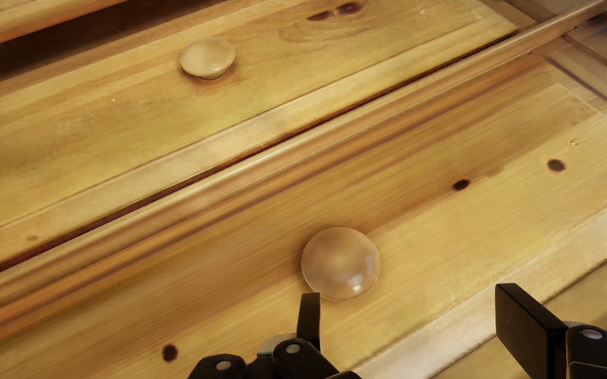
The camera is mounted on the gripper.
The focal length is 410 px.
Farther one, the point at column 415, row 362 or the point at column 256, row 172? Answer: the point at column 256, row 172
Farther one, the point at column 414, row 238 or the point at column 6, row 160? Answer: the point at column 6, row 160
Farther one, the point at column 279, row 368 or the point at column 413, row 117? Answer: the point at column 413, row 117
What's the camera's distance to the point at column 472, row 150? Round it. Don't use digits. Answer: thirty centimetres
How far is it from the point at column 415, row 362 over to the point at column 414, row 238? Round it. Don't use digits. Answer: eight centimetres
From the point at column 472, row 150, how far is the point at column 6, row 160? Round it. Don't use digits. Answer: thirty-five centimetres
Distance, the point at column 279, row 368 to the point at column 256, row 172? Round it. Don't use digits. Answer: twenty centimetres
